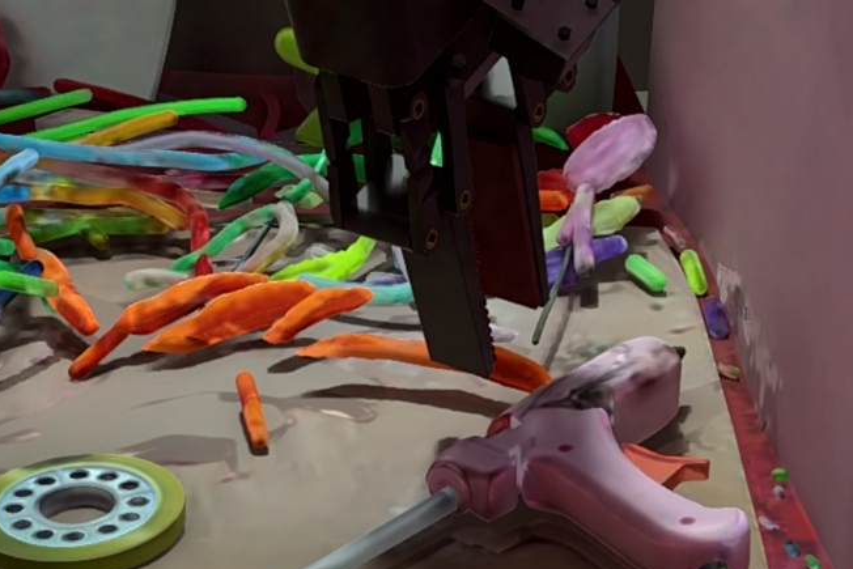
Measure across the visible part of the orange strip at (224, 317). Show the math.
True span ≈ 6.5 cm
Endpoints: (142, 345), (315, 287)
Span in pixels = √((315 − 142)² + (345 − 287)²) = 182 px
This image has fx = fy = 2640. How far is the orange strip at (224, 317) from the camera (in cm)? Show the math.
Distance from the camera = focal length × true span ÷ span in pixels = 2640 × 6.5 ÷ 182 = 94.3 cm
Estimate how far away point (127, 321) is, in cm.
92.4
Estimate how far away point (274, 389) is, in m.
0.911
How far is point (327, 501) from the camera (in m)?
0.843
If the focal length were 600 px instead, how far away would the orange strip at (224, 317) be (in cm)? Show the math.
Distance from the camera = focal length × true span ÷ span in pixels = 600 × 6.5 ÷ 182 = 21.4 cm
